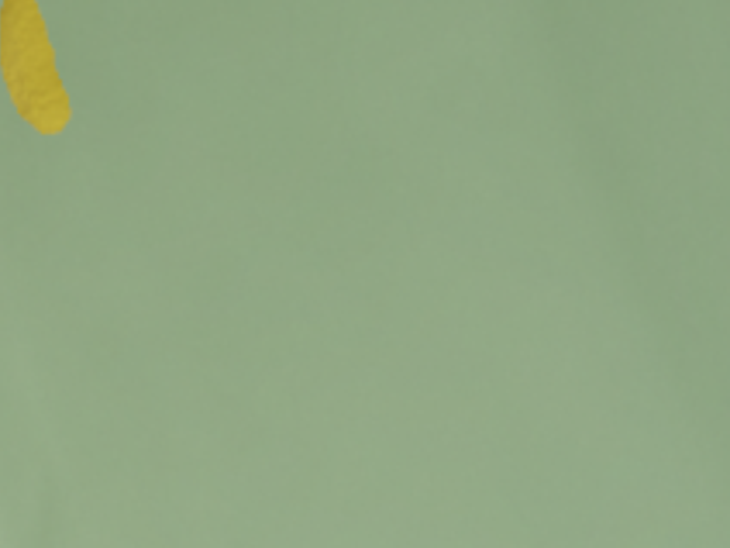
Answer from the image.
**Who's farther from the camera here, the surface at (8,191) or the surface at (521,522)? Reply in plain English.**
Of the surface at (8,191) and the surface at (521,522), the one sitting further away is the surface at (8,191).

**If I'm looking through this camera, how far away is the surface at (101,353)? Roughly is fine. Reply in plain English.**
From the look of it, the surface at (101,353) is 37 centimetres from the camera.

**Please compute the straight-line distance between the surface at (693,336) and the surface at (556,105). Roughly is fine. Reply in plain English.**
As the crow flies, the surface at (693,336) to the surface at (556,105) is 3 centimetres.

**Is the surface at (621,398) more remote from the camera than the surface at (249,270)?**
no

**Guess how far the surface at (556,105) is from the lens. Roughly is fine. Reply in plain English.**
The distance from the camera to the surface at (556,105) comes out to 27 centimetres.

